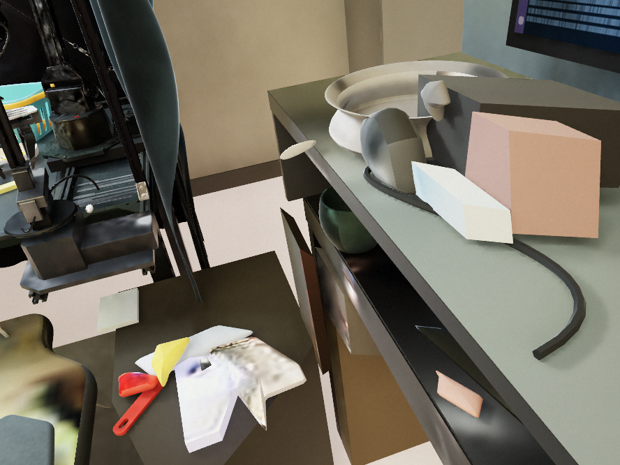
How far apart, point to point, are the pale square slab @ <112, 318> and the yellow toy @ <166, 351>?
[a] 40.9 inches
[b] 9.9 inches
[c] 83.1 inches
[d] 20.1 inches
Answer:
b
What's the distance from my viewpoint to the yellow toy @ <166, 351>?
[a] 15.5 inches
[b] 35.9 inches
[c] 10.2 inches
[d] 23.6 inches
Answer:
b
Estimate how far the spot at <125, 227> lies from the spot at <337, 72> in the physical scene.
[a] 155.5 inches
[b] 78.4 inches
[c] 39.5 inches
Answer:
b
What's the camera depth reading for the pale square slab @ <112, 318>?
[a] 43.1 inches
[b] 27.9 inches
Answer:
a
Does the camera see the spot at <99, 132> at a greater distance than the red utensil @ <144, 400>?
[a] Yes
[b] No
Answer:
a
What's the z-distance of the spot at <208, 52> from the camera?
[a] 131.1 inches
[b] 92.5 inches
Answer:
b
